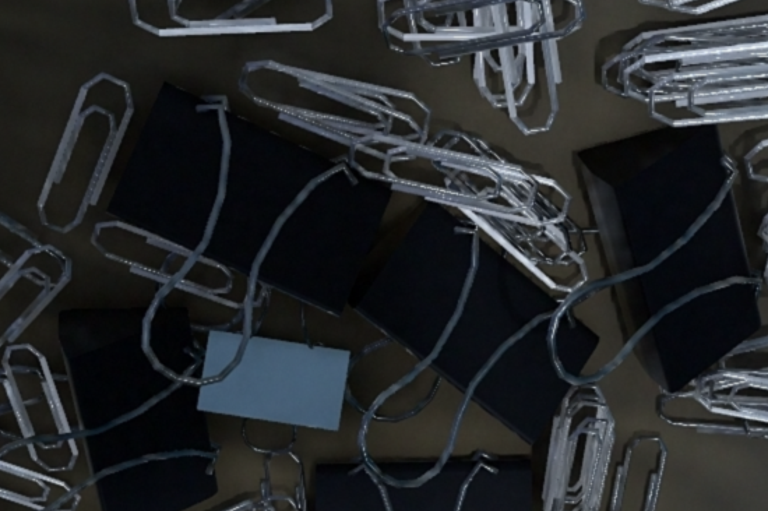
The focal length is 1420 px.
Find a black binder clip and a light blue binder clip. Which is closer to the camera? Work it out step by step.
Black binder clip: at (224, 196), depth ≈ 17.8 cm
Light blue binder clip: at (282, 381), depth ≈ 19.9 cm
Compare the depths: 17.8 < 19.9
Closer: black binder clip
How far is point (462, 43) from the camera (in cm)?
16.8
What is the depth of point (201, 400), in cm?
19.8
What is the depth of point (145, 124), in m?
0.18
